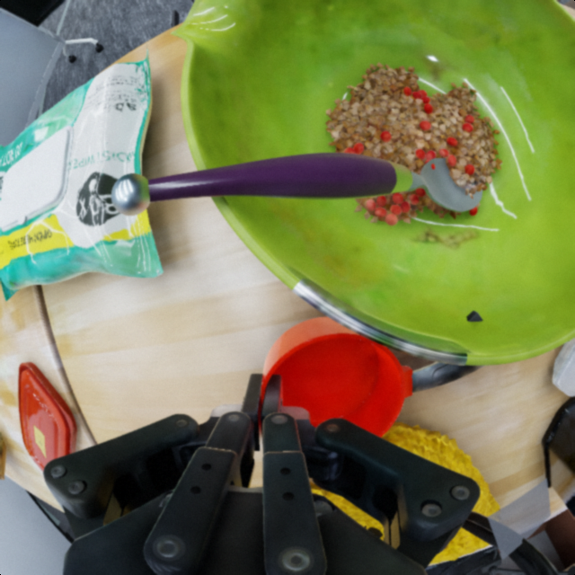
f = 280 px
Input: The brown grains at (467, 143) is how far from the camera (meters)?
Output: Approximately 0.118 meters
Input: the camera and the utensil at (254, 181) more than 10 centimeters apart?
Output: No
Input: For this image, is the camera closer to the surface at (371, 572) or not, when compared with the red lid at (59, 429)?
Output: Yes
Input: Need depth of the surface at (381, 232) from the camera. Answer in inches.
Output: Approximately 5.3 inches
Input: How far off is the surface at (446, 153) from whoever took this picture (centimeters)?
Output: Approximately 11.8 centimeters
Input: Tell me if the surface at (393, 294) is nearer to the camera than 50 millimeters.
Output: No
